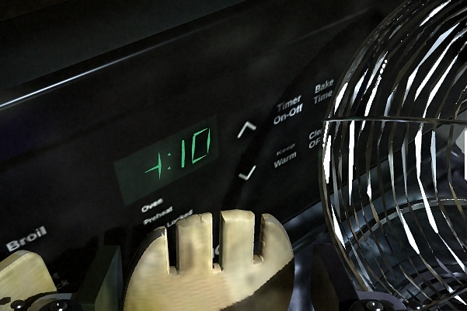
| side offset from the fingertips to the mesh strainer skimmer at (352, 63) | Right 0.053 m |
| estimated depth of the mesh strainer skimmer | 0.190 m |
| claw alignment to the surface at (273, 15) | Right 0.022 m, up 0.084 m |
